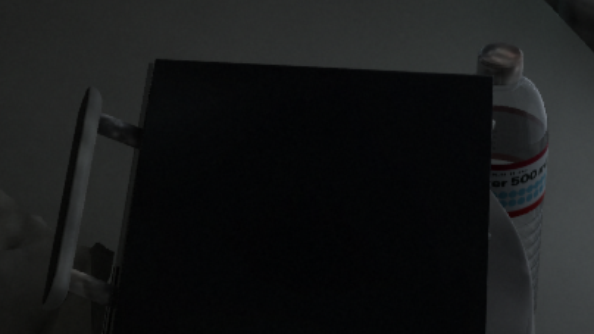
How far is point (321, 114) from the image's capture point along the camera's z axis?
7.886 ft

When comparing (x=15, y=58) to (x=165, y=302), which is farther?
(x=15, y=58)

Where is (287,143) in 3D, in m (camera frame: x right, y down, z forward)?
(-0.005, -0.013, 2.378)

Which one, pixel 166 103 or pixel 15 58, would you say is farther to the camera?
pixel 15 58

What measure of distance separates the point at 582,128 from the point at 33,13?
393 mm

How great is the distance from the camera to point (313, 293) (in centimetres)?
225.9

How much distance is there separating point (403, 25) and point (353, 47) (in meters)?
0.045

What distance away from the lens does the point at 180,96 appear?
7.926 feet

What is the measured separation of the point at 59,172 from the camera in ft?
8.897

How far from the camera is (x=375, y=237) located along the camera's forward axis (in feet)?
7.557

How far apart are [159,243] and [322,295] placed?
0.329 ft

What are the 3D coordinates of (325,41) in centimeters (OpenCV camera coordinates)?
(2.0, -8.5, 284.9)

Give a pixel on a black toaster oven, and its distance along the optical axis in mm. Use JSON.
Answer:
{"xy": [231, 258], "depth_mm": 2285}

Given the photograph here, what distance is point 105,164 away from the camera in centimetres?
272.1

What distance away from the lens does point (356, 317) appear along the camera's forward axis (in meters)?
2.242

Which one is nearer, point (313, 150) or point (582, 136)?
point (313, 150)

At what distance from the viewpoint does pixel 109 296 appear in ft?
7.461

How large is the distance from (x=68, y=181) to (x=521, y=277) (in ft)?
0.861
